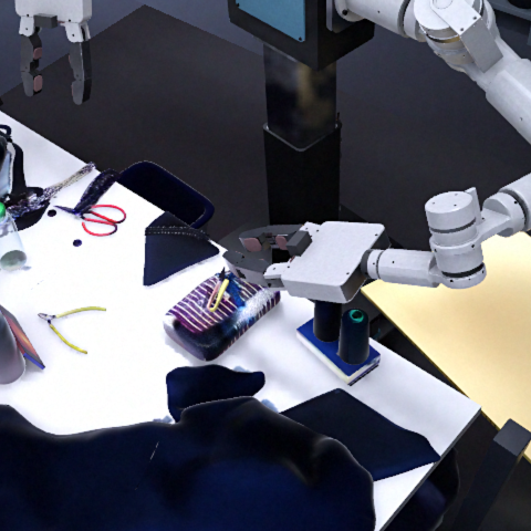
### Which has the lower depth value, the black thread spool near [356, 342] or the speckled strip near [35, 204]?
black thread spool

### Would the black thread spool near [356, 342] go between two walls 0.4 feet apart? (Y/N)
Y

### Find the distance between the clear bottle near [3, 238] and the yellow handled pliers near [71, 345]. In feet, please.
1

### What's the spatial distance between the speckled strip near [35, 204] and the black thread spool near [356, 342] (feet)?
3

